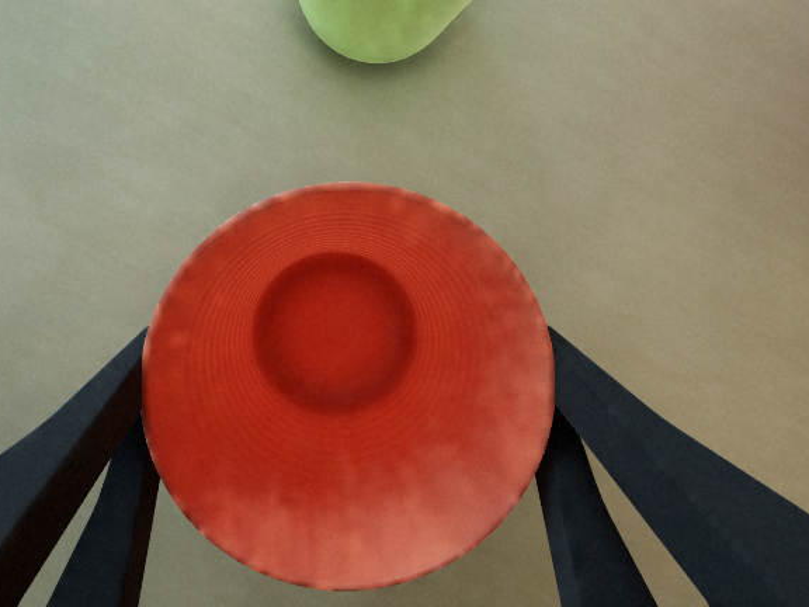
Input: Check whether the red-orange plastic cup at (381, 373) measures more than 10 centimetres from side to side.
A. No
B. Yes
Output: A
